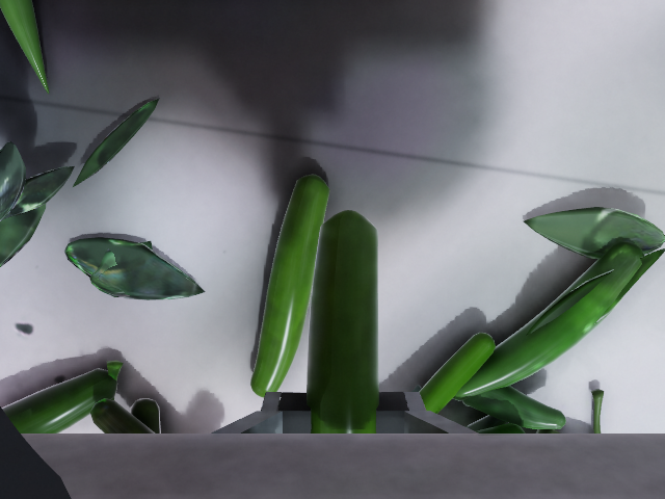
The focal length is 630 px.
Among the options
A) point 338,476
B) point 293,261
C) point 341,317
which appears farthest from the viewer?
point 293,261

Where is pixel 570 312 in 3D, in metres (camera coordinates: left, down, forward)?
(-0.114, 0.030, 0.300)

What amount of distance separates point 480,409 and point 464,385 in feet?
0.052

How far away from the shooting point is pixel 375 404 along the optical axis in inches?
7.10

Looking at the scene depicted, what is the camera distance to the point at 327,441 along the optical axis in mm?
141

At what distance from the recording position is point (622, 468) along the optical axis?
13.0 centimetres

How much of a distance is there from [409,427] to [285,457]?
0.055m

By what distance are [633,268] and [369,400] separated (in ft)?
0.599

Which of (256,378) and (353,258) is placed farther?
(256,378)

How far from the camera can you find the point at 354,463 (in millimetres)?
132

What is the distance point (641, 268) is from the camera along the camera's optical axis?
0.299m

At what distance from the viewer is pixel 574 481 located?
125 mm

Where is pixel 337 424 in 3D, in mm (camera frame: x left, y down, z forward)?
(-1, 49, 176)

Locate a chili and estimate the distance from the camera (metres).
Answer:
(536, 351), 0.303 metres

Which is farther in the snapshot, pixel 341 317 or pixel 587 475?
pixel 341 317

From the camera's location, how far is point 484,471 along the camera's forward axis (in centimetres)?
12.9

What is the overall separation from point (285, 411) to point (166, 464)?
0.053 m

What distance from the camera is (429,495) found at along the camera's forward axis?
120mm
